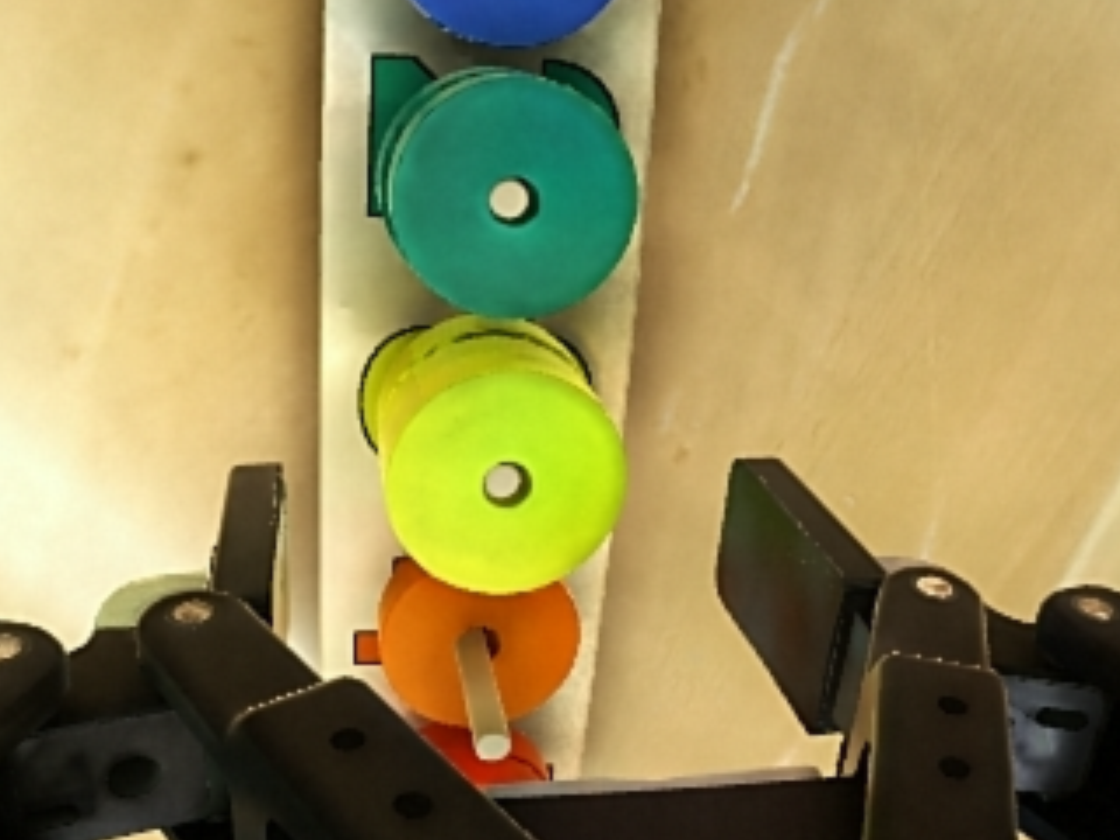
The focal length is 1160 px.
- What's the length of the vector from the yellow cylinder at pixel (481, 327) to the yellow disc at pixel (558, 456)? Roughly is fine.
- 3 cm
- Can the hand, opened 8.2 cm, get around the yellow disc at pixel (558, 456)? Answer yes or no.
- yes
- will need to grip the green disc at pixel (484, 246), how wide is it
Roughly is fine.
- 4 cm
